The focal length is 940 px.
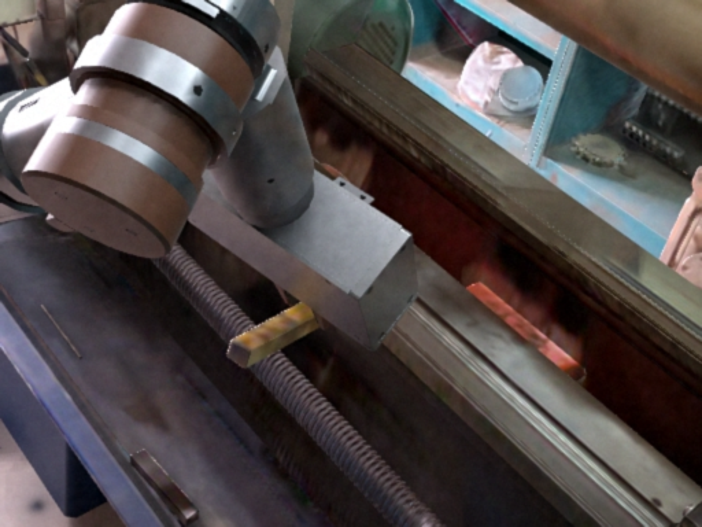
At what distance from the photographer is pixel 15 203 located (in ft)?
1.43

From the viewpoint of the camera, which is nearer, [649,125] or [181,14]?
[181,14]

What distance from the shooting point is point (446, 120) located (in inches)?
39.12

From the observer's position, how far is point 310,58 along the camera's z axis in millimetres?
1049

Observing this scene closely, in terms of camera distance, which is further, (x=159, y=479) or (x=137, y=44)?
(x=159, y=479)

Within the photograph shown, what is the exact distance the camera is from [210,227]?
0.54m

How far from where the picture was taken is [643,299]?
2.638 feet

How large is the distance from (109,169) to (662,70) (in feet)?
1.38

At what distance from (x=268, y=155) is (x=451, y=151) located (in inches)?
21.71

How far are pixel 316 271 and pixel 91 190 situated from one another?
0.18 m

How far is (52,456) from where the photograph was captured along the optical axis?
4.823ft

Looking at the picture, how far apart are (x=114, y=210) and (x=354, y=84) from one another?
731mm

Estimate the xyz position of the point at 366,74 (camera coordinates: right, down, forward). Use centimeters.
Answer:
(1.8, -20.9, 104.2)

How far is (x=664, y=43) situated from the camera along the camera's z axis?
594 millimetres

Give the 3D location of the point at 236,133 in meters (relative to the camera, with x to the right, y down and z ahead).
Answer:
(-0.041, -0.046, 0.335)

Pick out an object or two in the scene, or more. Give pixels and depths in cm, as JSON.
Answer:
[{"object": "toothed disc", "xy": [601, 157], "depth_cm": 182.6}]

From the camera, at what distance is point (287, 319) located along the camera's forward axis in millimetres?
596

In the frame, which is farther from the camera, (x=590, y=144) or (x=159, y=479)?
(x=590, y=144)
